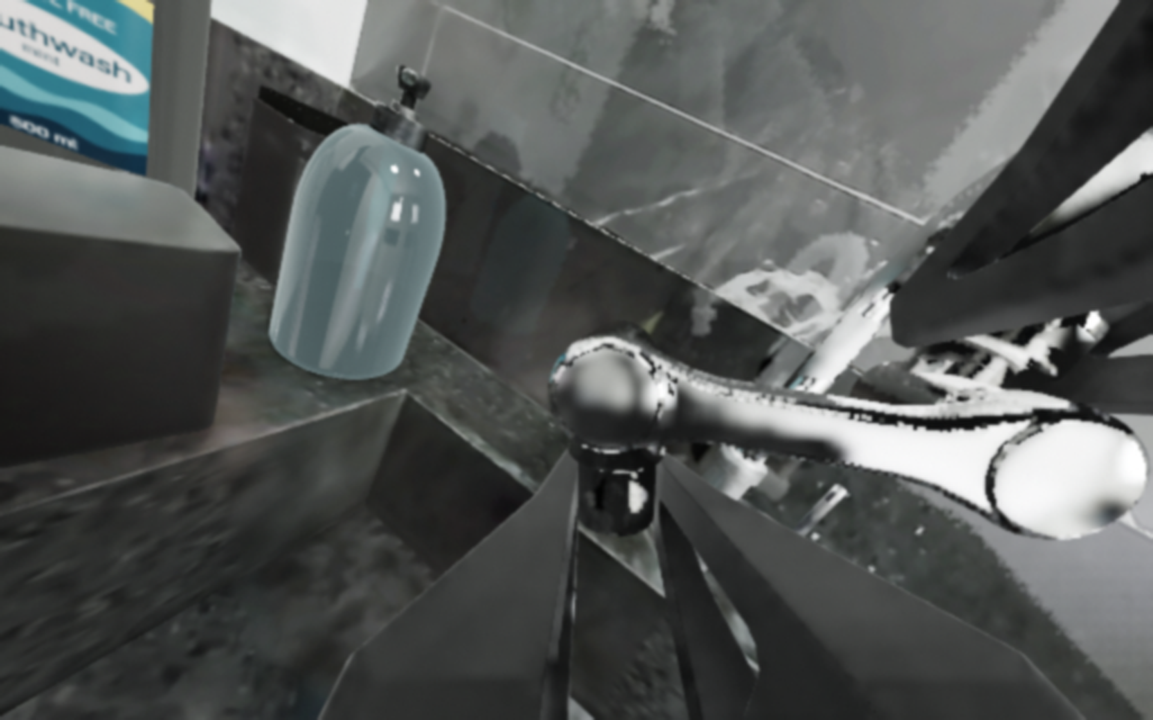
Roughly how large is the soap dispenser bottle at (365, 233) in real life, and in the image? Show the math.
Actual span ≈ 13.7 cm
Edge pixels: (336, 377), (385, 135)
Span in the image = √((385 - 336)² + (377 - 135)²) = 247 px
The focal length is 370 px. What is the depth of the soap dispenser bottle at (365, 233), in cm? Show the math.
Depth = focal length · actual span / span in the image = 370 · 13.7 / 247 = 20.5 cm
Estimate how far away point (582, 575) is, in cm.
22.4
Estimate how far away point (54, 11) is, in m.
0.17
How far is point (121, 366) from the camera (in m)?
0.13
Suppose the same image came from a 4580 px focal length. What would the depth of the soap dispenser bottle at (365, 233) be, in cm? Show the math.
Depth = focal length · actual span / span in the image = 4580 · 13.7 / 247 = 254.0 cm
